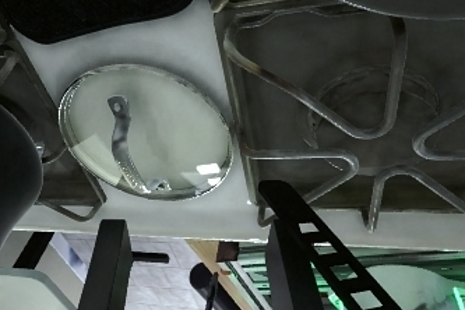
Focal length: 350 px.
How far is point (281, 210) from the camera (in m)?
0.074
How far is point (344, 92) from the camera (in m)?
0.270
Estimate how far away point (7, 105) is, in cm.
37.2
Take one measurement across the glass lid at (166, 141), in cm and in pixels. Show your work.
Real size ~ 16.8 cm
Opposite edges: (64, 90), (229, 173)
Size in pixels = sqrt((229 - 64)**2 + (173 - 90)**2) = 185 px
